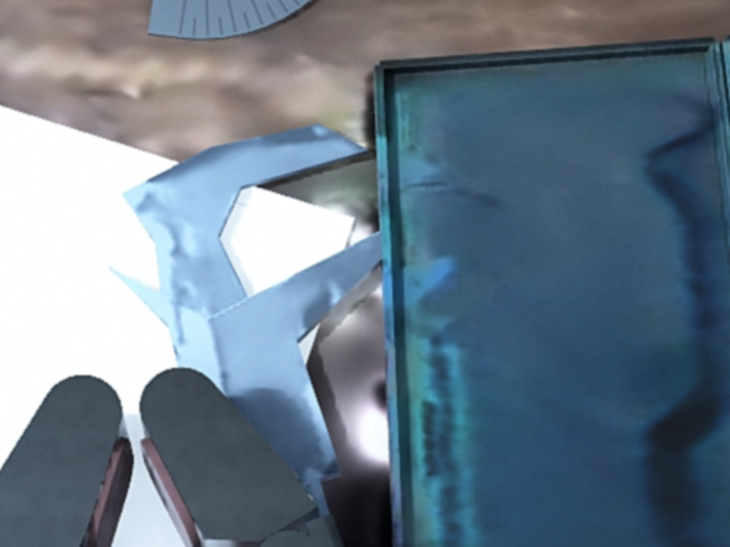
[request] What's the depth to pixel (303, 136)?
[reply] Pixel (303, 136) sits about 78.2 centimeters away.
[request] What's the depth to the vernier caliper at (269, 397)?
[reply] The vernier caliper at (269, 397) sits about 76.2 centimeters away.
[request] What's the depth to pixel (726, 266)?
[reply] Pixel (726, 266) sits about 78.0 centimeters away.
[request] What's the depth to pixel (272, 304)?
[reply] Pixel (272, 304) sits about 76.8 centimeters away.
